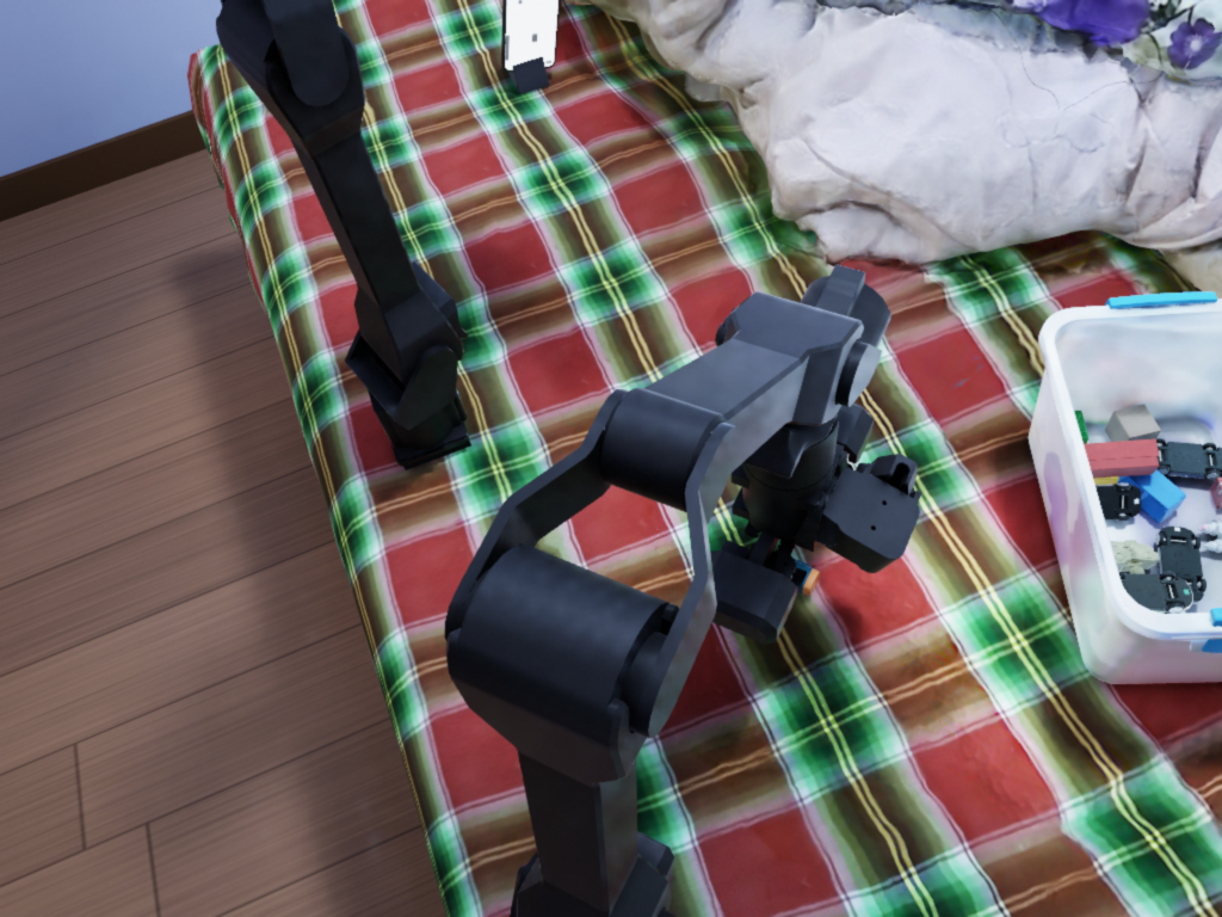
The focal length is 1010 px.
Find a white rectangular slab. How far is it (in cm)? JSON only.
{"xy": [525, 48], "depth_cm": 110.8}
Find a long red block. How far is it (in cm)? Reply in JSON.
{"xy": [1134, 456], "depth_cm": 75.0}
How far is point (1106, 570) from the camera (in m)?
0.621
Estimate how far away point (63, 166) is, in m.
1.878
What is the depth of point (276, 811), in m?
1.213
